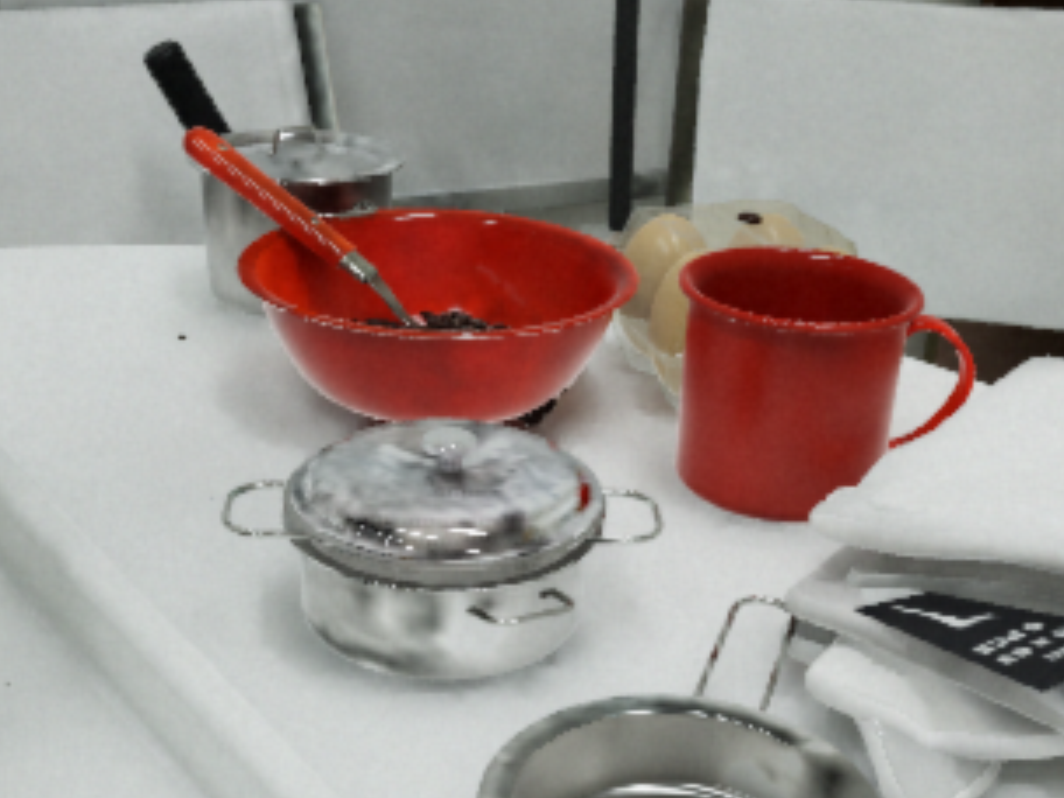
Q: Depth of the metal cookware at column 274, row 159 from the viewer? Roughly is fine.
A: 73 cm
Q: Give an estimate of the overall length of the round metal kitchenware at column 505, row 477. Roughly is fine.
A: 10 cm
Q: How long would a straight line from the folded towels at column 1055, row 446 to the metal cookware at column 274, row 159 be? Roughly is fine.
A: 40 cm
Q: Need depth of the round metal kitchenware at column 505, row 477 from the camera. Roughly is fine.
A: 48 cm
